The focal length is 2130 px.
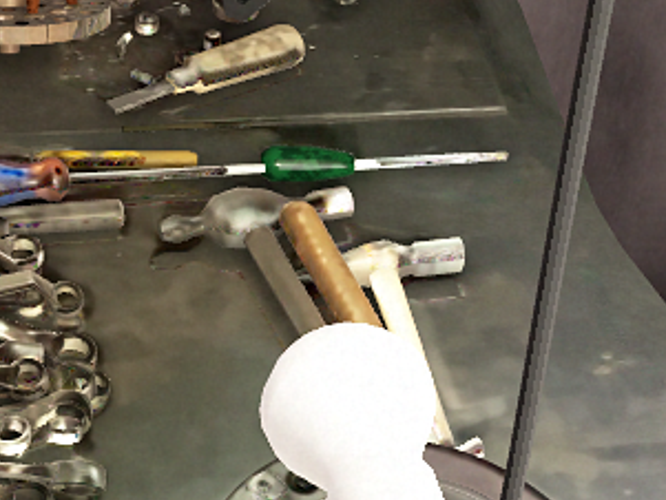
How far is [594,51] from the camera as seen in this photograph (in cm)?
41.5

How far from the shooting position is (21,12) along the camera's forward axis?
4.545 feet

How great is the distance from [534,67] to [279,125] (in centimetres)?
19.9

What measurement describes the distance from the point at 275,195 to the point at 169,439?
0.190 m

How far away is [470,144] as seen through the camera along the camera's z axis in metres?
1.395

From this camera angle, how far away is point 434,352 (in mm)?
1238

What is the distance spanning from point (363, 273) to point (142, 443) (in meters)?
0.180

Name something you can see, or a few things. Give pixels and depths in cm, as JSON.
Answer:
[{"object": "small hammer", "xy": [315, 248], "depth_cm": 124.2}, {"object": "green screwdriver", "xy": [293, 164], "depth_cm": 133.2}, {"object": "round perforated disc", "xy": [9, 12], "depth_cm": 138.4}]

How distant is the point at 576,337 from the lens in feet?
4.130

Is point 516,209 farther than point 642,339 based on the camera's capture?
Yes

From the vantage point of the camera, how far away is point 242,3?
139.8cm

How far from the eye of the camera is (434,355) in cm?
123.7

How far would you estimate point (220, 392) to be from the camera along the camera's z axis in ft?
3.932

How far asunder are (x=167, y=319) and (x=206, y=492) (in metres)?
0.138

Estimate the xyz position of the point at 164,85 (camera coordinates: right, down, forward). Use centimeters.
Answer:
(-10.9, -10.7, 138.6)

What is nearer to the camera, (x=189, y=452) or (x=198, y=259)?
(x=189, y=452)

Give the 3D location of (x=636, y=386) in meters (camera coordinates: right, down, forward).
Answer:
(0.175, 0.079, 1.231)

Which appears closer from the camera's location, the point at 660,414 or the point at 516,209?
the point at 660,414
